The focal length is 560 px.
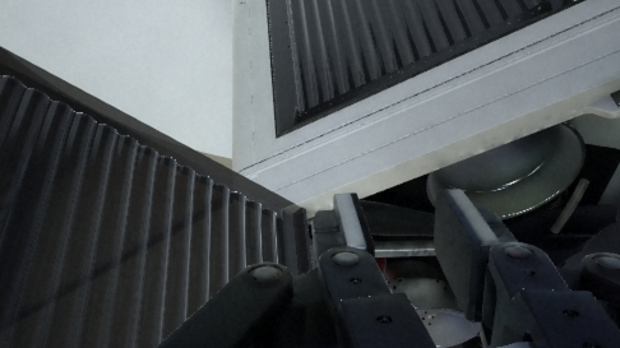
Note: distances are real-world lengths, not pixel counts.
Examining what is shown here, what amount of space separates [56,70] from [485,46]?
484 mm

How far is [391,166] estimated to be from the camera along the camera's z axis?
0.320 metres

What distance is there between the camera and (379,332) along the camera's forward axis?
92 mm

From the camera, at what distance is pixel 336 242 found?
143mm

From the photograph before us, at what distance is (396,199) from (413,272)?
64 millimetres

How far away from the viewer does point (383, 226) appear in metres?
0.365

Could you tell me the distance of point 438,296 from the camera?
400mm

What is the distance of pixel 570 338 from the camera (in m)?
0.090

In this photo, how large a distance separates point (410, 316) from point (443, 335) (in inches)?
15.32

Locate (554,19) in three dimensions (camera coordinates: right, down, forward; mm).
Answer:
(137, -87, 326)

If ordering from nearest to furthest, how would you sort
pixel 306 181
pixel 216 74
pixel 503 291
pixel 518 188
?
pixel 503 291 → pixel 306 181 → pixel 518 188 → pixel 216 74

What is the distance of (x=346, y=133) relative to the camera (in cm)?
35.3

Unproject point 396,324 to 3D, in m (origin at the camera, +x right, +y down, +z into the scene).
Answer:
(0.014, 0.025, 0.094)

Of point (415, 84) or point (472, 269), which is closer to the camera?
point (472, 269)

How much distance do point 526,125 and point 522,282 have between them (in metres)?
0.209

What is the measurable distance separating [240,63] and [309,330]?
363mm

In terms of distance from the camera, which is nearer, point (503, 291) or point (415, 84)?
point (503, 291)

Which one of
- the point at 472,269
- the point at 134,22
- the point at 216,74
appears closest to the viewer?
the point at 472,269

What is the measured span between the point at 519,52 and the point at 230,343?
0.280 meters

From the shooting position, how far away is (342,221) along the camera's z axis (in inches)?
5.76

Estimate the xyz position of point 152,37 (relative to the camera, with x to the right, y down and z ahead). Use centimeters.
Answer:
(-17.0, -14.7, 60.6)

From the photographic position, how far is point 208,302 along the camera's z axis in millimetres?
109

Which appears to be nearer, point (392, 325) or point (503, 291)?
point (392, 325)
